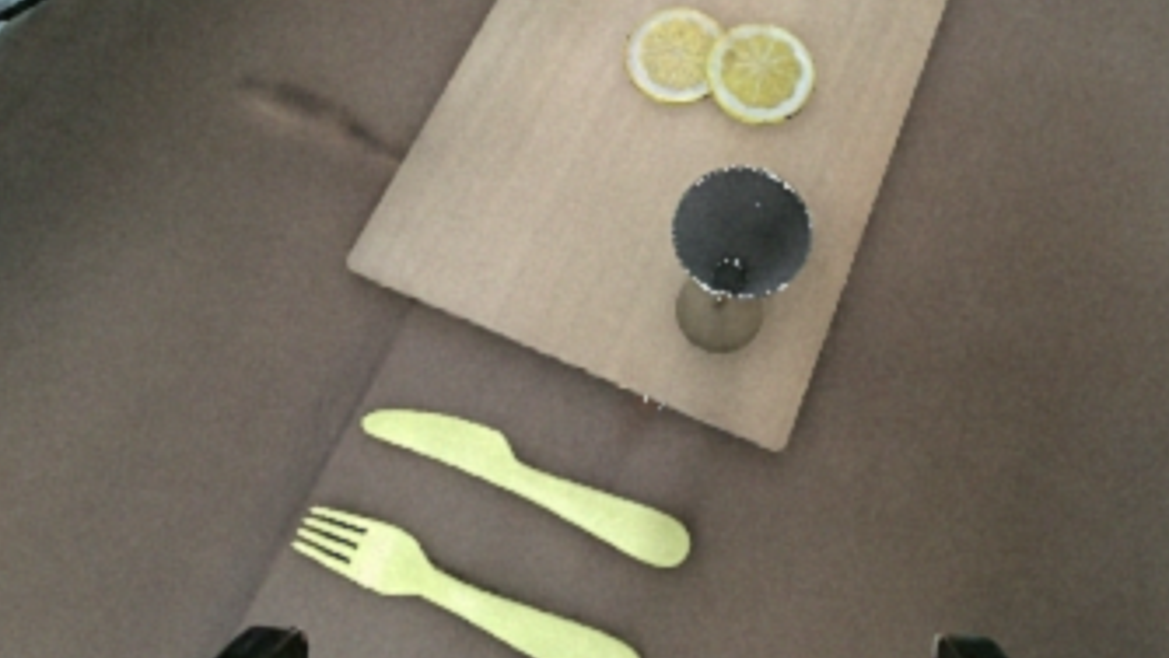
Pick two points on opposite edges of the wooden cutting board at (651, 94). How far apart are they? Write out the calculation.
Actual size ≈ 23.8 cm
Edge pixels: (483, 23), (877, 190)
Size in the image = √((877 − 483)² + (190 − 23)²) = 428 px
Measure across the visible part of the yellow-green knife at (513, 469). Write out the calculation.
Actual size ≈ 16.2 cm
Edge pixels: (385, 409), (688, 551)
Size in the image = √((688 − 385)² + (551 − 409)²) = 335 px
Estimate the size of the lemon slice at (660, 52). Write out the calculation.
Actual size ≈ 4.5 cm
Edge pixels: (626, 45), (706, 62)
Size in the image = √((706 − 626)² + (62 − 45)²) = 82 px
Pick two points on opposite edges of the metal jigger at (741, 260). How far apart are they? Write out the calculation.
Actual size ≈ 4.5 cm
Edge pixels: (679, 260), (808, 260)
Size in the image = 808 − 679 = 129 px
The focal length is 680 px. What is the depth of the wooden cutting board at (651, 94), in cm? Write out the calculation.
Distance = focal length × actual size / size in the image = 680 × 23.8 / 428 = 37.8 cm
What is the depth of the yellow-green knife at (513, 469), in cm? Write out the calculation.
Distance = focal length × actual size / size in the image = 680 × 16.2 / 335 = 32.9 cm
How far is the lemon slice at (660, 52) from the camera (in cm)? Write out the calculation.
Distance = focal length × actual size / size in the image = 680 × 4.5 / 82 = 37.3 cm
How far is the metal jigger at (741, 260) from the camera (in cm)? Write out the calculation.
Distance = focal length × actual size / size in the image = 680 × 4.5 / 129 = 23.7 cm
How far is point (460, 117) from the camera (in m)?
0.37
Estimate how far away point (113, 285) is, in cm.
35.8
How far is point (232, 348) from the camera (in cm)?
34.9
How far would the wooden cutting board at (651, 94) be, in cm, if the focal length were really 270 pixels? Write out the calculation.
Distance = focal length × actual size / size in the image = 270 × 23.8 / 428 = 15.0 cm
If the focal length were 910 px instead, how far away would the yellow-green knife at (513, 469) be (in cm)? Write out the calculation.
Distance = focal length × actual size / size in the image = 910 × 16.2 / 335 = 44.0 cm
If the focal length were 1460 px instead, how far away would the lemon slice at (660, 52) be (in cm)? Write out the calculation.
Distance = focal length × actual size / size in the image = 1460 × 4.5 / 82 = 80.1 cm
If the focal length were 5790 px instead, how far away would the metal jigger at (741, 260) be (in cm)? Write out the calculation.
Distance = focal length × actual size / size in the image = 5790 × 4.5 / 129 = 202.0 cm
